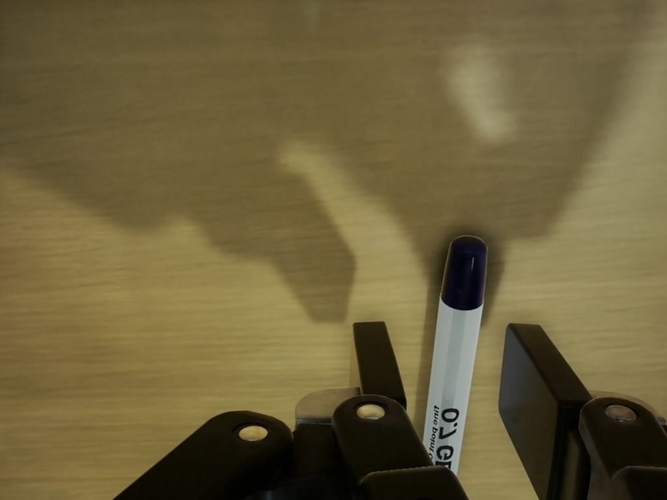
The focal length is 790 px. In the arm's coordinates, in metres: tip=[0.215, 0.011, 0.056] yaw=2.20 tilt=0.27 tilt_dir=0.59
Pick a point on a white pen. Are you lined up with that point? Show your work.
White pen: pixel (444, 439)
Where the gripper would land: (431, 313)
Error right in the image ≈ 0.005 m
Error up in the image ≈ -0.031 m
Image right, in the arm's axes = (cos(yaw), sin(yaw)) = (cos(2.20), sin(2.20)) = (-0.589, 0.808)
Image up, in the arm's axes = (-sin(yaw), cos(yaw)) = (-0.808, -0.589)
Move = error right × image right + error up × image up = 0.005 × (-0.589, 0.808) + (-0.031) × (-0.808, -0.589) = (0.022, 0.022) m
Target = tip + move = (0.215, 0.011) + (0.022, 0.022) = (0.237, 0.033) m
Length of the move = √(0.022² + 0.022²) = 0.031 m
Lined up (within 0.02 m)? 0.031 ≥ 0.02, so no
